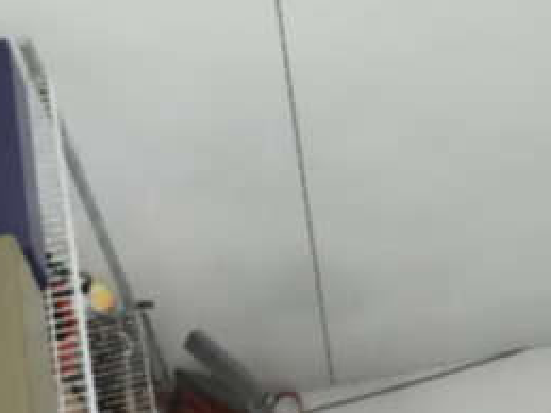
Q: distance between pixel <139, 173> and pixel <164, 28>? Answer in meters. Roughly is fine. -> 0.4 m
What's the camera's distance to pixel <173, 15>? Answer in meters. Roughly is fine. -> 2.4 m
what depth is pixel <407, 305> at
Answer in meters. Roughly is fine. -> 3.3 m
